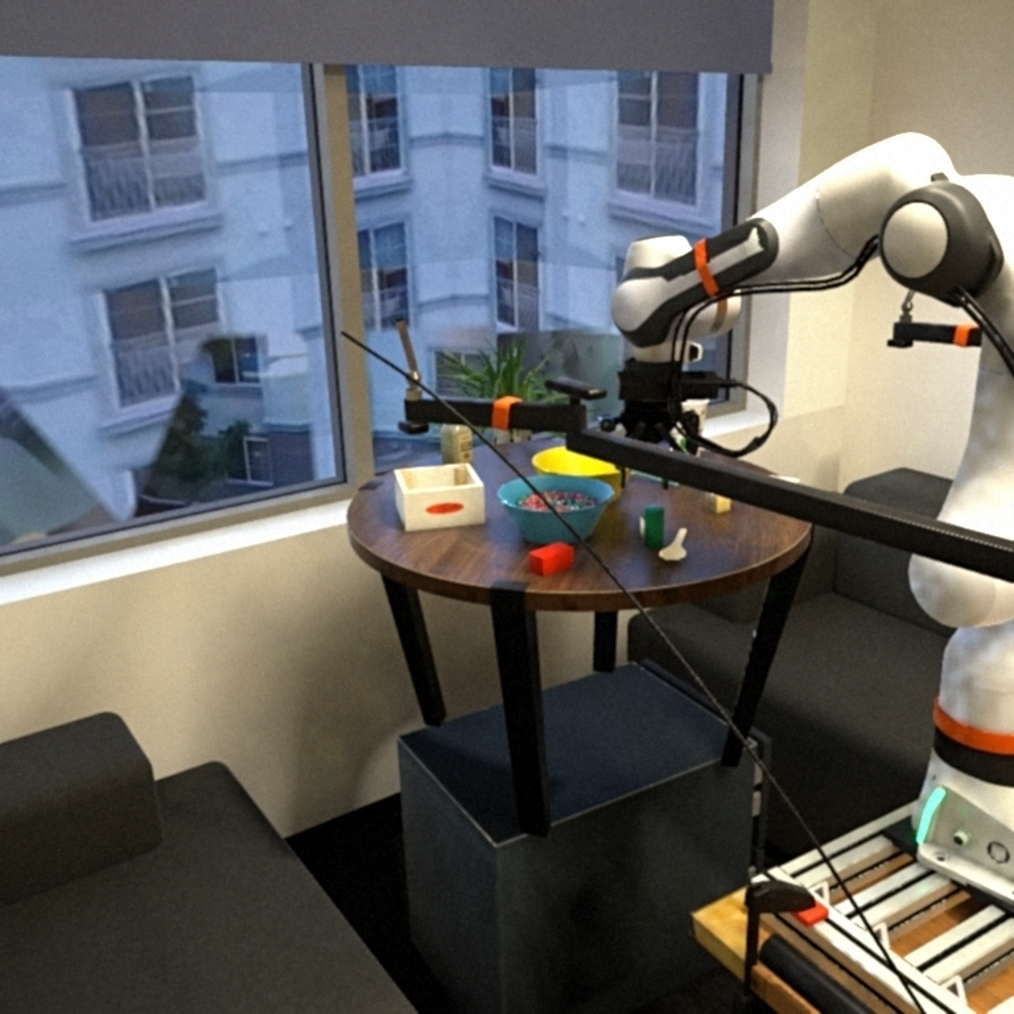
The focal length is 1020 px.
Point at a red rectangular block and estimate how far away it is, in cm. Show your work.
Location: (563, 557)
Edge pixels: (529, 567), (572, 551)
Span in the image = √((572 − 529)² + (567 − 551)²) = 46 px
Physical span ≈ 6.7 cm
Distance from the camera = focal length × physical span ÷ span in the image = 1020 × 6.7 ÷ 46 = 148.6 cm
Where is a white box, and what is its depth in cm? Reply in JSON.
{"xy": [458, 502], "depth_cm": 161.0}
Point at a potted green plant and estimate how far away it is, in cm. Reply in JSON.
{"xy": [501, 383], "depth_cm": 233.9}
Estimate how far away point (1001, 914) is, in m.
1.028
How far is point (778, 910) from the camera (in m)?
1.007
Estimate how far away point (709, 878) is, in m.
1.891
